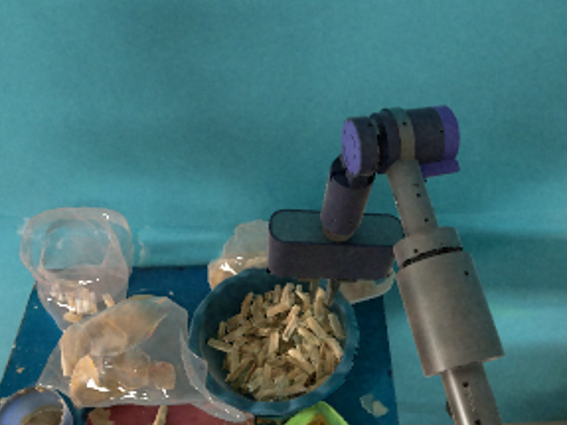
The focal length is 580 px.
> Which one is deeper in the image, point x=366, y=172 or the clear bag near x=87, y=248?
The clear bag near x=87, y=248
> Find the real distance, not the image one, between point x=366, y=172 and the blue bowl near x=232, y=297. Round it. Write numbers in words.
Forty-two centimetres
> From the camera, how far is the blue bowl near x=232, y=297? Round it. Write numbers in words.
Ninety centimetres
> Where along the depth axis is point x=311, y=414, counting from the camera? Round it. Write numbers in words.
Seventy-nine centimetres
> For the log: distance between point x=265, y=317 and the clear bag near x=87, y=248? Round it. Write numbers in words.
Thirty-three centimetres
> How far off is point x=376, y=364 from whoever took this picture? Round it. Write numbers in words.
Eighty-eight centimetres
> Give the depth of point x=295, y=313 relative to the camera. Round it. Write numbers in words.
Eighty-four centimetres
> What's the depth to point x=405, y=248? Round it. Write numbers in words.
Fifty-one centimetres
